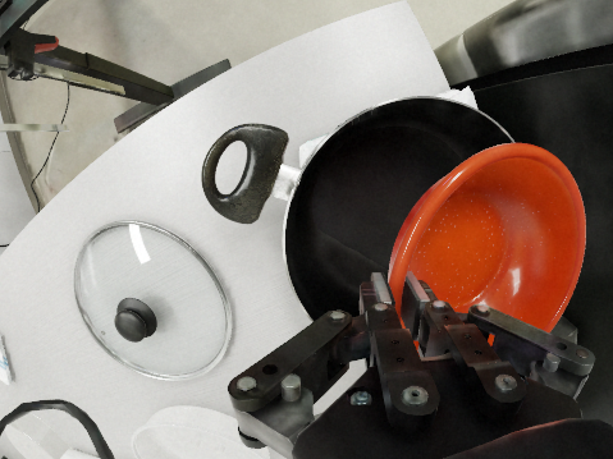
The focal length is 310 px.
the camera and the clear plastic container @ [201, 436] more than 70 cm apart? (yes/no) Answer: No.
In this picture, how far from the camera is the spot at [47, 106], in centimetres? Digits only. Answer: 112.1
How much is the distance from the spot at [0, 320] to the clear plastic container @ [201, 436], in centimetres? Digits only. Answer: 47.3
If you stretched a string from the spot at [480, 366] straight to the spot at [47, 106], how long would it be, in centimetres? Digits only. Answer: 185.1
